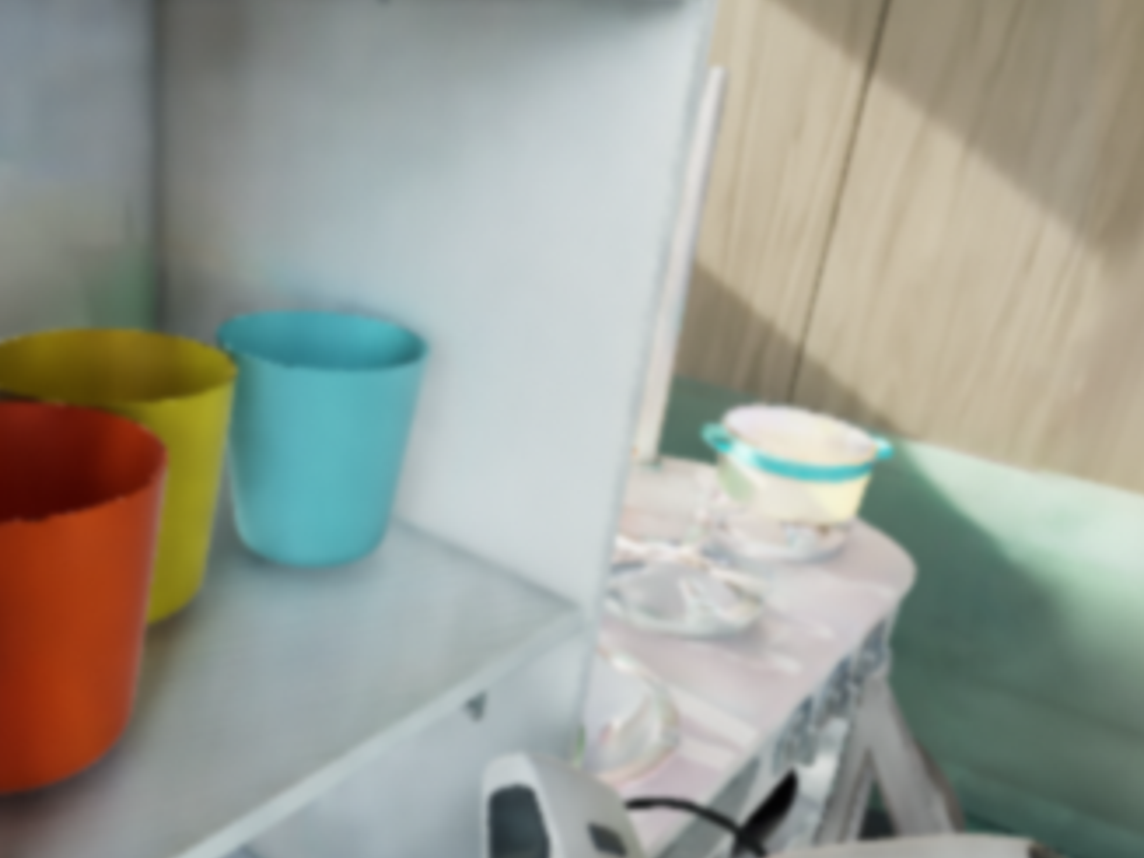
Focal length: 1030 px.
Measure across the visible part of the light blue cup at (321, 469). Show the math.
Physical size ≈ 10.5 cm
Opposite edges: (321, 311), (321, 567)
Size in pixels = 567 − 311 = 256 px
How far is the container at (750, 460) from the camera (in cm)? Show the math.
Physical size ≈ 12.1 cm
Opposite edges: (714, 445), (863, 483)
Size in pixels = √((863 − 714)² + (483 − 445)²) = 154 px
Distance from the camera = focal length × physical size / size in pixels = 1030 × 12.1 / 154 = 80.9 cm
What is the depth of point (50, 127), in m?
0.442
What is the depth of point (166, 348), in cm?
36.0
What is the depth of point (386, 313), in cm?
41.9
